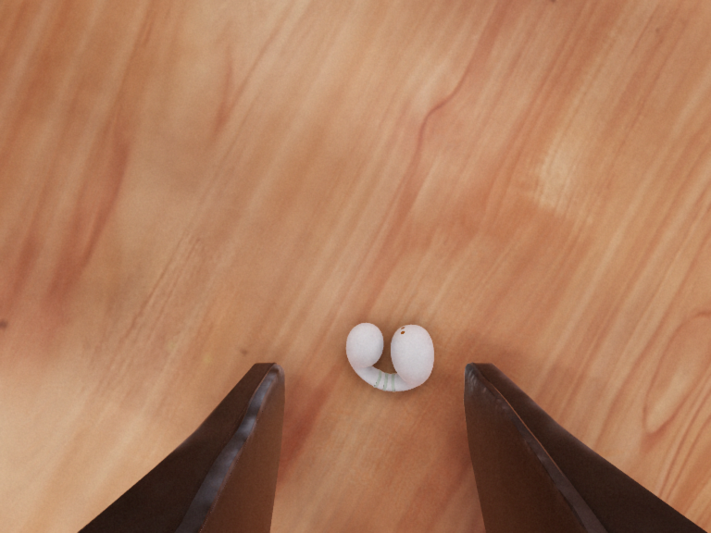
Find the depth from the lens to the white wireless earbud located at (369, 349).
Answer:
around 0.094 m
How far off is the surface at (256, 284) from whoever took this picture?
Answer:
around 0.107 m
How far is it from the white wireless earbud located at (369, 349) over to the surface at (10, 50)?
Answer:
around 0.152 m
